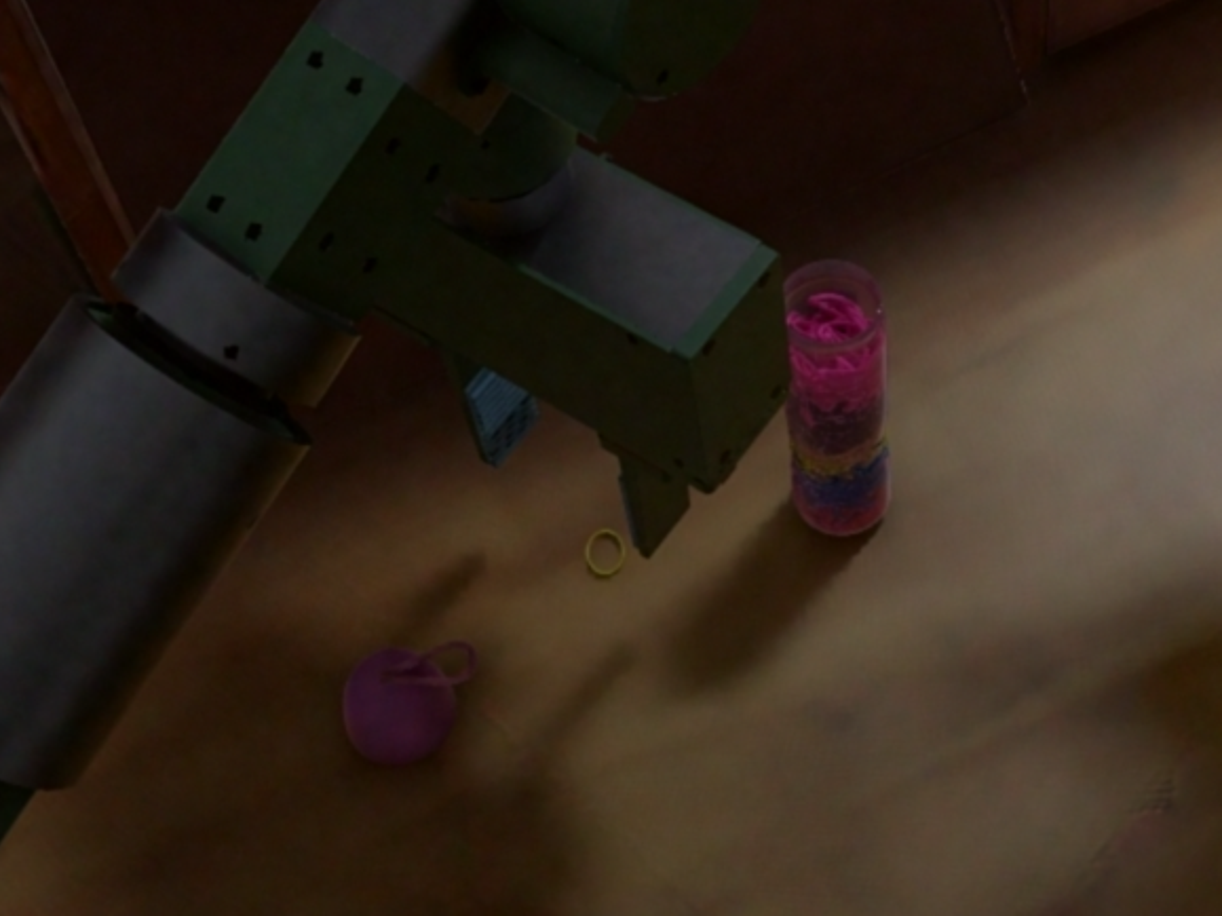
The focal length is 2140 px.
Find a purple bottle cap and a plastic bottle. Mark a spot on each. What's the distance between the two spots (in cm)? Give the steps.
Purple bottle cap: at (389, 705), depth ≈ 70.4 cm
Plastic bottle: at (817, 414), depth ≈ 69.8 cm
Difference across the image ≈ 17.0 cm
Depth difference = 70.4 - 69.8 = 0.6 cm
Total distance = √(difference across the image² + depth difference²) = √(17.0² + 0.6²) = 17.0 cm
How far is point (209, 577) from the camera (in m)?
0.458
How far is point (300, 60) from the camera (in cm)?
45.7
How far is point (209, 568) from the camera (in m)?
0.455
